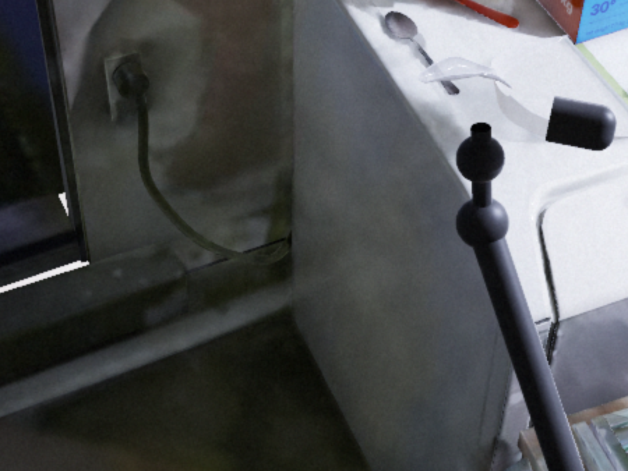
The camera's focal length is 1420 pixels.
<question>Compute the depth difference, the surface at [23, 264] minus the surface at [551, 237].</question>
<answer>~0.90 m</answer>
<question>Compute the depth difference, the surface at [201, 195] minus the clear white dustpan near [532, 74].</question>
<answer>~0.81 m</answer>
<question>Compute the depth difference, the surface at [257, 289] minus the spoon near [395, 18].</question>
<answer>~0.84 m</answer>
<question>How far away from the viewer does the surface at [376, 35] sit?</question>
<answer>~1.87 m</answer>
